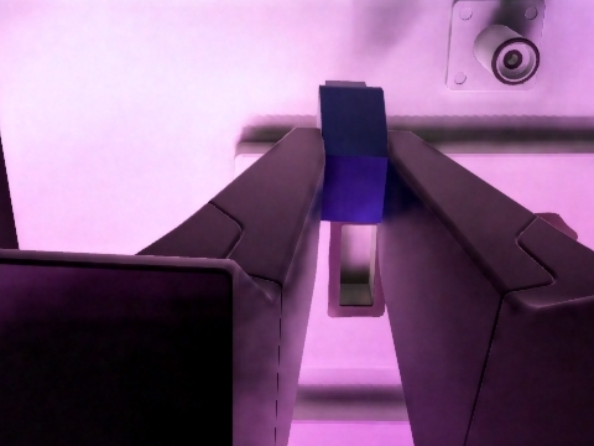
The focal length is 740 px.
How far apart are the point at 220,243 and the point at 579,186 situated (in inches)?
4.09

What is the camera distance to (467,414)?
0.072 metres

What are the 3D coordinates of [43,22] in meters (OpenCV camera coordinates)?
(-0.050, -0.039, 0.145)

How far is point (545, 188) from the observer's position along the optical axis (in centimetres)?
15.0

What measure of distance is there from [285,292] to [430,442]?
31mm

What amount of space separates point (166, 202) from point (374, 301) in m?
0.050

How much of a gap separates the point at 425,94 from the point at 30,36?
0.262 feet

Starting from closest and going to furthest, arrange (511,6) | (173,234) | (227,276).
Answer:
(227,276) < (173,234) < (511,6)

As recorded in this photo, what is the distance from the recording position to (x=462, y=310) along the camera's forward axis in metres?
0.072

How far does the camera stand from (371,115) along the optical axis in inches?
4.23

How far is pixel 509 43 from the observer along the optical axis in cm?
13.0

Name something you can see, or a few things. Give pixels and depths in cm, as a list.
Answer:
- small blue block [355,122]: 10.6 cm

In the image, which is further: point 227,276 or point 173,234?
point 173,234

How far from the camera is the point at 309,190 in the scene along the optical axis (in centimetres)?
8.3

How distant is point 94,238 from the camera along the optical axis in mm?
164

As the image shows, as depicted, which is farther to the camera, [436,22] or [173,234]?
[436,22]

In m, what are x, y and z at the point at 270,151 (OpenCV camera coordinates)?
(-0.003, -0.009, 0.096)

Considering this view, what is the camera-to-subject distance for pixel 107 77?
0.489 feet
